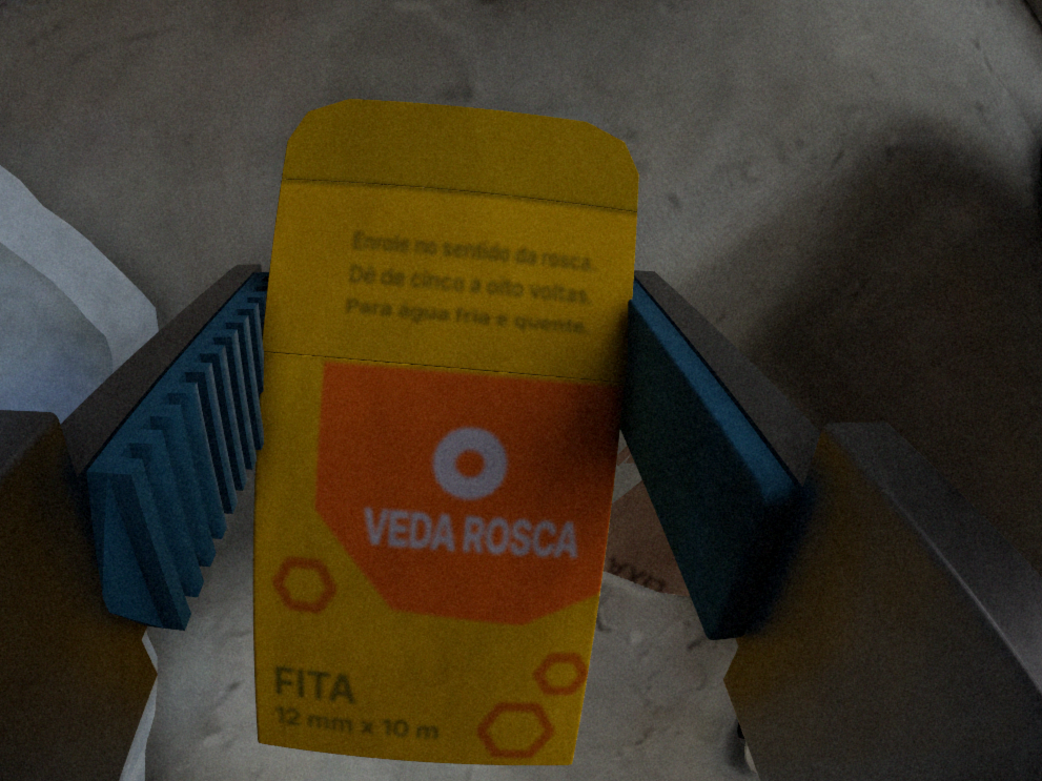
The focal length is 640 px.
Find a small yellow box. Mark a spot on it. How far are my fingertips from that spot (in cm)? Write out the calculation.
Where the fingertips would meet: pixel (443, 325), depth: about 8.6 cm
Small yellow box: pixel (450, 310), depth: about 7.3 cm
Ahead = object depth - fingertip depth = 7.3 - 8.6 = -1.3 cm
Right of the fingertips: about 0.2 cm
Down from the fingertips: about -0.1 cm
Distance = sqrt(ahead^2 + right^2 + down^2) = sqrt((-1.3)^2 + 0.2^2 + (-0.1)^2) = 1.3 cm
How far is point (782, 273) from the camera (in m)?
0.209
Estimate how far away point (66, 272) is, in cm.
9.3
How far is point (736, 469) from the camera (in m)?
0.044
